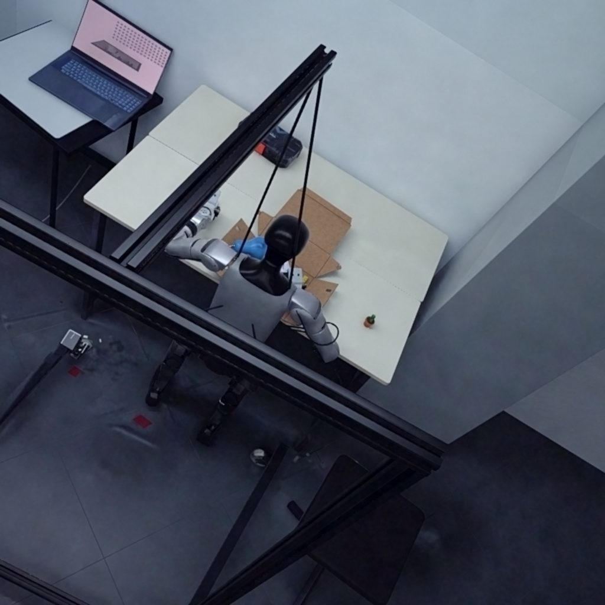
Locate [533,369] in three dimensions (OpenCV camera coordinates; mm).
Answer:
(845, 245, 2371)

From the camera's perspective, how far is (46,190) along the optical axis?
307.6 cm

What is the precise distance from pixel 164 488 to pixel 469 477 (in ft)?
4.620

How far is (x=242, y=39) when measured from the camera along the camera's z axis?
2.491m

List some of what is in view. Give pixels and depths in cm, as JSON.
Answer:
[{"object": "laptop", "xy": [110, 77], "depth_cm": 273.6}]

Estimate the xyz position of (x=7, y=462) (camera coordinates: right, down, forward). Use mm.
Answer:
(-1082, 588, 2380)

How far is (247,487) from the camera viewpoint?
2637mm

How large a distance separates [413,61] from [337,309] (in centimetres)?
90.6

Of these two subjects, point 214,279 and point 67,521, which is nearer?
point 214,279

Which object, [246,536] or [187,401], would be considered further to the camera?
[187,401]

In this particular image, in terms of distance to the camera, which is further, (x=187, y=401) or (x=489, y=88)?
(x=187, y=401)

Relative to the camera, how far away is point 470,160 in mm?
2429

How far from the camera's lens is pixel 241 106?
106.69 inches

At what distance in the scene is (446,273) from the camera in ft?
8.709

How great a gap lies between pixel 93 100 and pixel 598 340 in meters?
2.116

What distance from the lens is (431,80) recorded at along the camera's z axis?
228.0 centimetres

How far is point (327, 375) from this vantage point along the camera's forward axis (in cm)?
305.7

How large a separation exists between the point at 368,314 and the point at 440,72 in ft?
2.875
